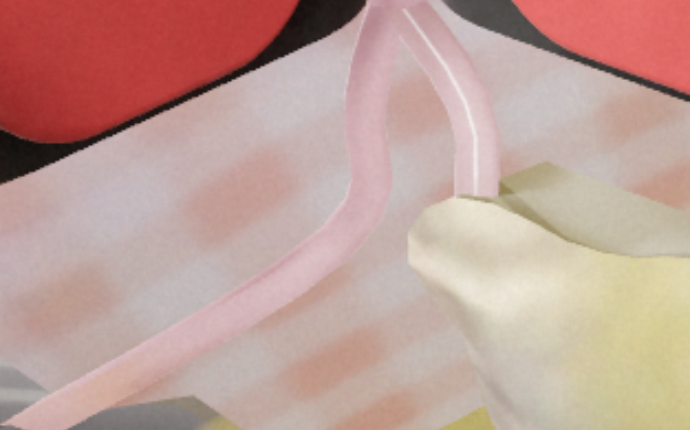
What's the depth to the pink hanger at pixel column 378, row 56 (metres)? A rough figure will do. 0.16 m.
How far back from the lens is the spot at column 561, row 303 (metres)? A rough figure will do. 0.15 m.
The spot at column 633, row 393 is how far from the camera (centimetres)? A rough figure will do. 15 cm.
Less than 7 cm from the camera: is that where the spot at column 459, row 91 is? No.
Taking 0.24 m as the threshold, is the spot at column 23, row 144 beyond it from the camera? No.
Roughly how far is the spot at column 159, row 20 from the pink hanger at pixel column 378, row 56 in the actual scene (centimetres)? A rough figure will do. 3 cm.
